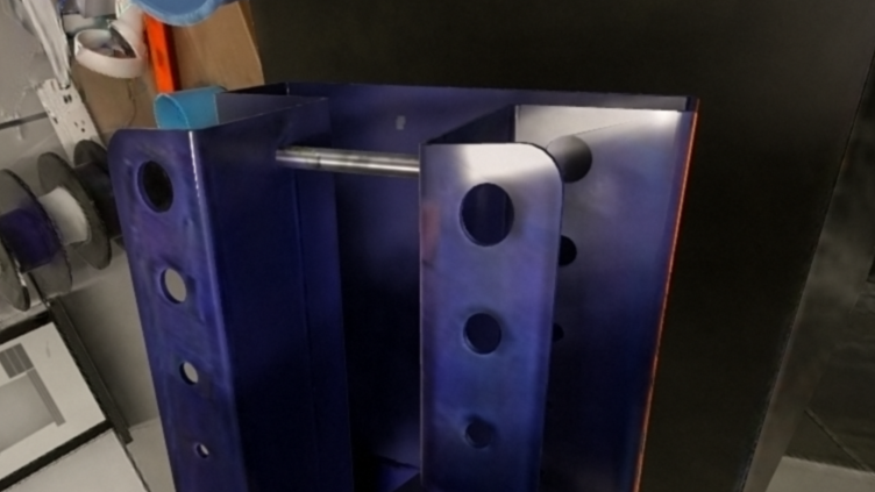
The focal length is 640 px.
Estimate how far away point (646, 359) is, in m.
0.155
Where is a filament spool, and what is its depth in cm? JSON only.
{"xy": [70, 202], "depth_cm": 101.1}
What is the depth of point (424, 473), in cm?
13.2
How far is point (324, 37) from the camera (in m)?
0.354
